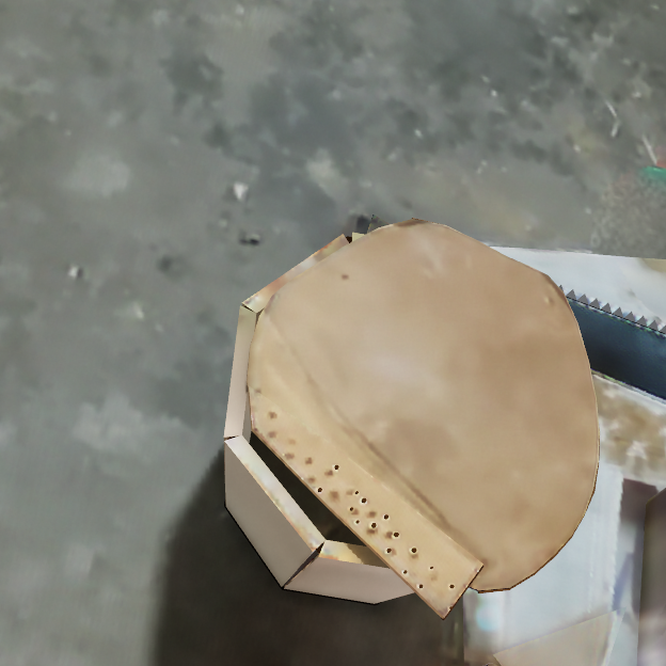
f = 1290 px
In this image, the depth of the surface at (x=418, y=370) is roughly 55.8 cm.
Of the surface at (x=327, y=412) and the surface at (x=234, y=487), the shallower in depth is the surface at (x=327, y=412).
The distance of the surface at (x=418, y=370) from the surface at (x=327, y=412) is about 4.6 cm.
